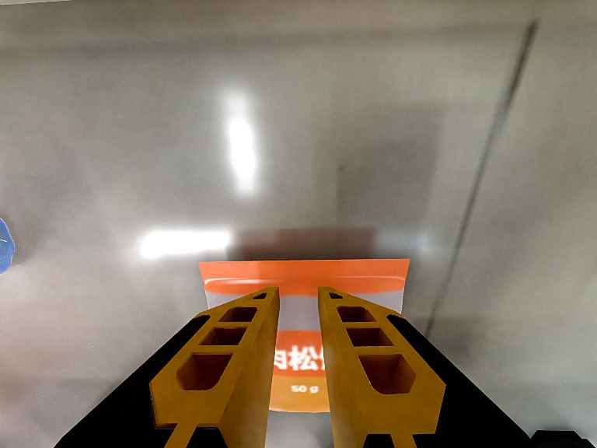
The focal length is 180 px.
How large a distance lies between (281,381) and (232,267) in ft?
0.24

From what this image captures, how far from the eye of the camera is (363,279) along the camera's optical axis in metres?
0.10

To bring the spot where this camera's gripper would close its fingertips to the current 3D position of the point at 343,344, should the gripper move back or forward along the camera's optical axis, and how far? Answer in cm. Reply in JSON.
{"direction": "back", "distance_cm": 4.4}

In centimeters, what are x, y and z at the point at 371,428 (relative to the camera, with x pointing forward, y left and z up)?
(3.0, -1.2, -3.4)

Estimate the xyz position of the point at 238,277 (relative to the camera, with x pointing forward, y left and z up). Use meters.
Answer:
(0.107, 0.036, -0.032)

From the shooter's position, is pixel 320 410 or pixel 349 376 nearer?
pixel 349 376

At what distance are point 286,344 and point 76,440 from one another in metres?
0.08

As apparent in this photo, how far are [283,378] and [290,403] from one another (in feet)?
0.08

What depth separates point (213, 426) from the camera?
31mm

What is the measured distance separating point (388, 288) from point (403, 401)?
0.08 metres

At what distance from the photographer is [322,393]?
0.362 feet

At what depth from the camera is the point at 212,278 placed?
0.11 m

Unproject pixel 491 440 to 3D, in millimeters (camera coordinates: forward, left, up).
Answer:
(28, -30, -34)

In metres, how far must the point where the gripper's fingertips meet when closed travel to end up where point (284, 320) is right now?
0.02

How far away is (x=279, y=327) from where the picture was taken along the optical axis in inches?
3.89

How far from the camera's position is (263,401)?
62 millimetres

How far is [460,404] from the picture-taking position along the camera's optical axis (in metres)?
0.03

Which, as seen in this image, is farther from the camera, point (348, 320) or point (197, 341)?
point (348, 320)

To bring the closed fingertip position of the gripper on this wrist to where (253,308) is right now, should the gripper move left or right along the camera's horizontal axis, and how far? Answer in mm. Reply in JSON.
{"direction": "left", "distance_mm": 17}

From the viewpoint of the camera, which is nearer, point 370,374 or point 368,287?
point 370,374

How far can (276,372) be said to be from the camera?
4.11 inches

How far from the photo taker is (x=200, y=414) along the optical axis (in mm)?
33

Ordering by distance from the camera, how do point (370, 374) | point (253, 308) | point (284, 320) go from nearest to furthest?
point (370, 374) < point (253, 308) < point (284, 320)

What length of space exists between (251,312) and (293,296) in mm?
36

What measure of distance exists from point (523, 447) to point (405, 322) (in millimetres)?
31

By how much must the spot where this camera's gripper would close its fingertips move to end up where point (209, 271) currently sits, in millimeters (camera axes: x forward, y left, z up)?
(13, 52, 8)

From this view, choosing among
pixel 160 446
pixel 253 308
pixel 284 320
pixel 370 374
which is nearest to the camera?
pixel 160 446
